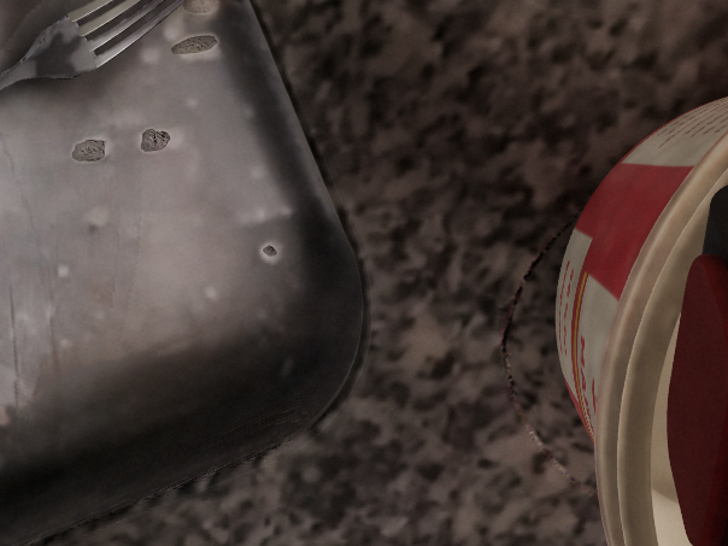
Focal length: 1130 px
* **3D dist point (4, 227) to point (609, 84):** 29 centimeters.
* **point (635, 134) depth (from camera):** 39 centimeters.
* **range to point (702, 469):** 14 centimeters.
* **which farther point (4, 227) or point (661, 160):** Point (4, 227).
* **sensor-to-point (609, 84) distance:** 39 centimeters.
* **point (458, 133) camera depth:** 39 centimeters.
